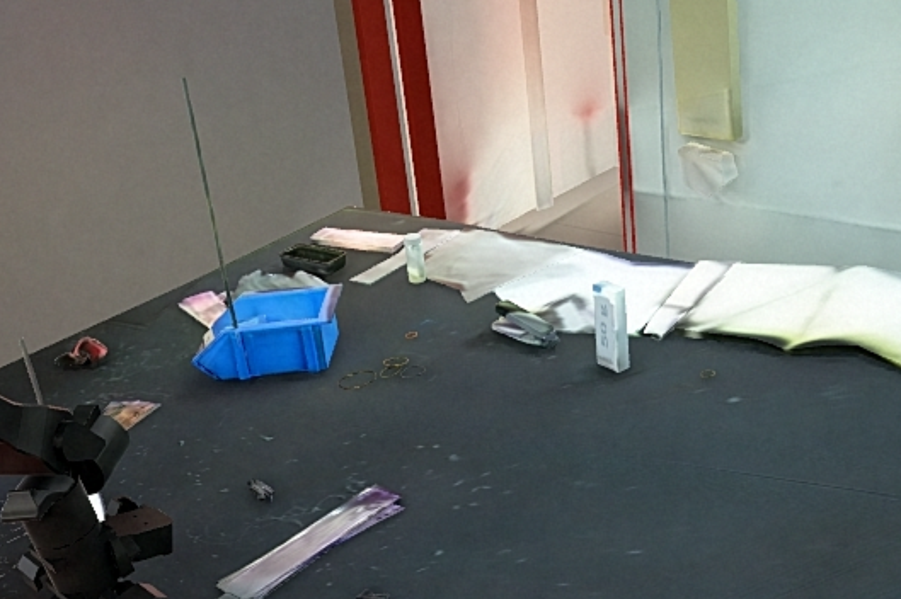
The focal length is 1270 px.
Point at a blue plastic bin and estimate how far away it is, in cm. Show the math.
Position in the image: (305, 310)
Opposite edges: (204, 338), (337, 327)
Span in pixels = sqrt((337 - 204)**2 + (338 - 327)**2) = 133 px
Real span ~ 18.1 cm
Depth = focal length * real span / span in pixels = 1270 * 18.1 / 133 = 172.8 cm
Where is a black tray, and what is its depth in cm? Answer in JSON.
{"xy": [295, 257], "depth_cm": 208.4}
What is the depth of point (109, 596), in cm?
114.3
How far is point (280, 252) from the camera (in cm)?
210.8
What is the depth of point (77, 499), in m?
1.114
